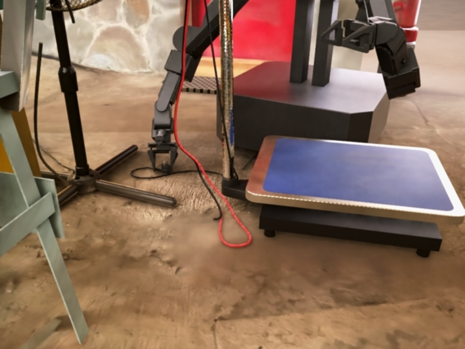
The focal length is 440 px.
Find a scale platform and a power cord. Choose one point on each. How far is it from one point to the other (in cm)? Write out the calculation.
Scale platform: at (412, 175), depth ~ 124.7 cm
Power cord: at (224, 129), depth ~ 122.5 cm
Difference across the image ~ 55.1 cm
Depth difference = 124.7 - 122.5 = 2.2 cm
Total distance = sqrt(difference across the image**2 + depth difference**2) = sqrt(55.1**2 + 2.2**2) = 55.1 cm
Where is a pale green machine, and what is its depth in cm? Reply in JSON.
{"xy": [41, 211], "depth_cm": 75.3}
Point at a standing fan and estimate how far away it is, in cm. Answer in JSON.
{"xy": [89, 181], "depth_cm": 142.4}
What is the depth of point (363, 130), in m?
1.506
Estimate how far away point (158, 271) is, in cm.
111.0
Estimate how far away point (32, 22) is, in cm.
66.4
